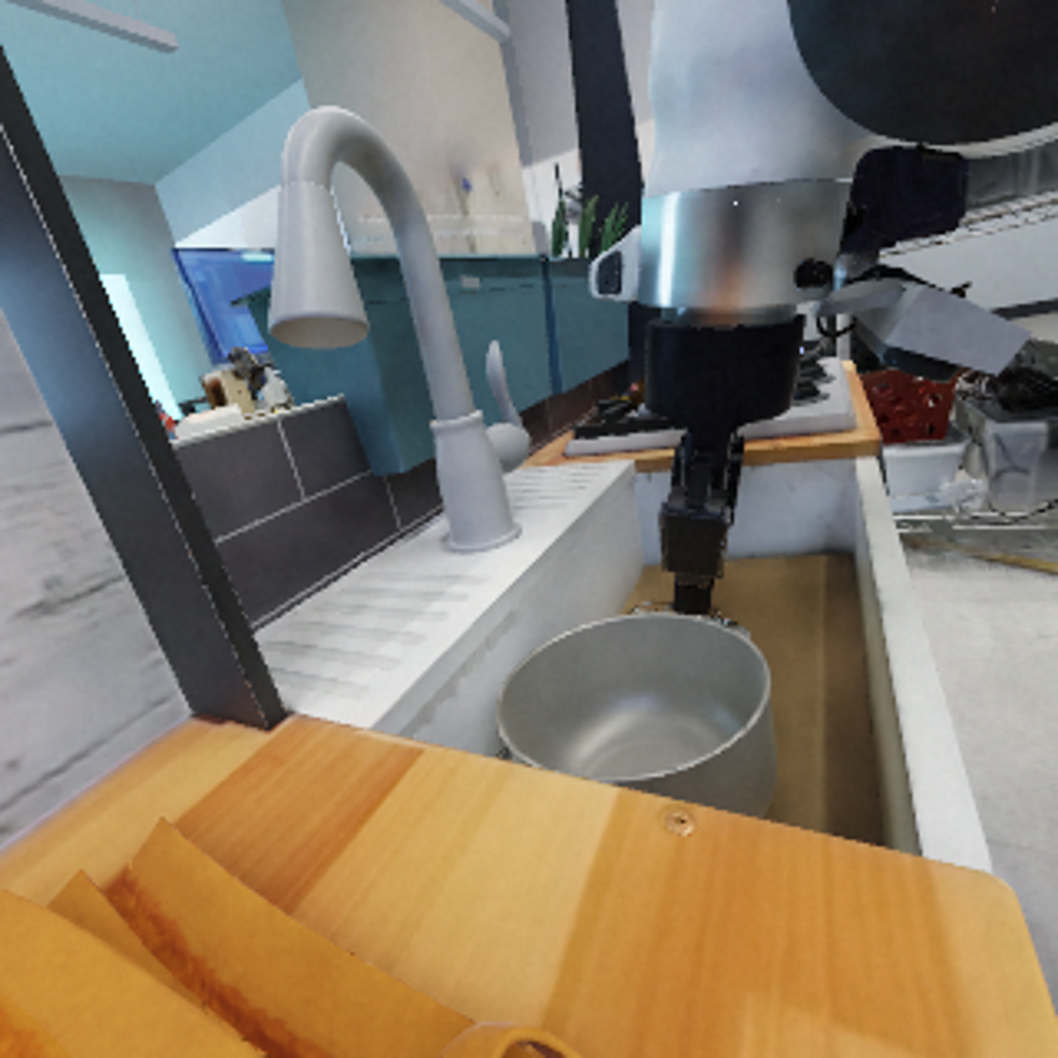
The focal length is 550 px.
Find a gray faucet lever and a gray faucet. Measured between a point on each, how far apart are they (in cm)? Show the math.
Gray faucet lever: at (510, 461), depth ≈ 33.7 cm
Gray faucet: at (484, 524), depth ≈ 31.4 cm
Gap in the image plane ≈ 4.2 cm
Depth gap = 33.7 - 31.4 = 2.3 cm
Distance = √(gap in the image plane² + depth gap²) = √(4.2² + 2.3²) = 4.8 cm
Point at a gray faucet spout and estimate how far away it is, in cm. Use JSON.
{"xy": [312, 226], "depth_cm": 20.1}
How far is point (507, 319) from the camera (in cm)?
42.9
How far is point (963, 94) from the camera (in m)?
0.125
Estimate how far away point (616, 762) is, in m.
0.278
